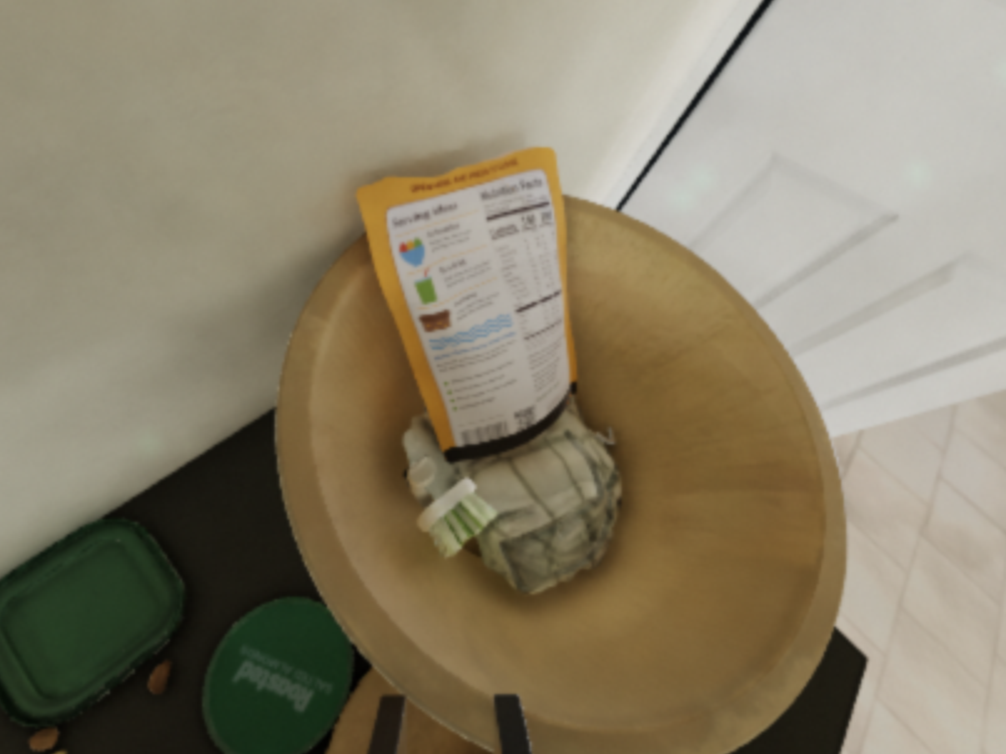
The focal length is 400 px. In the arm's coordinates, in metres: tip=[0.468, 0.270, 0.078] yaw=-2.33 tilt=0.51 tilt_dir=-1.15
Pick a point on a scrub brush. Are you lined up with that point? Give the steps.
Scrub brush: at (463, 515)
Where the gripper would land: (430, 691)
Offset right in the picture ≈ 0.021 m
Offset up in the picture ≈ 0.068 m
Picture right, in the arm's axes = (cos(yaw), sin(yaw)) = (cos(-2.33), sin(-2.33)) = (-0.688, -0.725)
Picture up, in the arm's axes = (-sin(yaw), cos(yaw)) = (0.725, -0.688)
Move = offset right × picture right + offset up × picture up = 0.021 × (-0.688, -0.725) + 0.068 × (0.725, -0.688) = (0.035, -0.062) m
Target = tip + move = (0.468, 0.270) + (0.035, -0.062) = (0.503, 0.208) m
Distance to move = √(0.035² + (-0.062)²) = 0.071 m
Lined up (within 0.02 m)? 0.071 ≥ 0.02, so no
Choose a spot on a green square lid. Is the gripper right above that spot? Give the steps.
Green square lid: at (63, 665)
Where the gripper would land: (430, 691)
Offset right in the picture ≈ -0.195 m
Offset up in the picture ≈ -0.010 m (measured in the arm's xy plane; from this camera angle, the point appears above the landing spot)
Picture right, in the arm's axes = (cos(yaw), sin(yaw)) = (cos(-2.33), sin(-2.33)) = (-0.688, -0.725)
Picture up, in the arm's axes = (-sin(yaw), cos(yaw)) = (0.725, -0.688)
Move = offset right × picture right + offset up × picture up = -0.195 × (-0.688, -0.725) + (-0.010) × (0.725, -0.688) = (0.127, 0.148) m
Target = tip + move = (0.468, 0.270) + (0.127, 0.148) = (0.595, 0.418) m
Distance to move = √(0.127² + 0.148²) = 0.195 m
Lined up (within 0.02 m)? 0.195 ≥ 0.02, so no
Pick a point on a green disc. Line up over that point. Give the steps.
Green disc: at (278, 682)
Where the gripper would land: (430, 691)
Offset right in the picture ≈ -0.073 m
Offset up in the picture ≈ -0.023 m (measured in the arm's xy plane; from this camera angle, the point appears above the landing spot)
Picture right, in the arm's axes = (cos(yaw), sin(yaw)) = (cos(-2.33), sin(-2.33)) = (-0.688, -0.725)
Picture up, in the arm's axes = (-sin(yaw), cos(yaw)) = (0.725, -0.688)
Move = offset right × picture right + offset up × picture up = -0.073 × (-0.688, -0.725) + (-0.023) × (0.725, -0.688) = (0.034, 0.069) m
Target = tip + move = (0.468, 0.270) + (0.034, 0.069) = (0.502, 0.339) m
Distance to move = √(0.034² + 0.069²) = 0.077 m
Lined up before the move (within 0.02 m)? 0.077 ≥ 0.02, so no
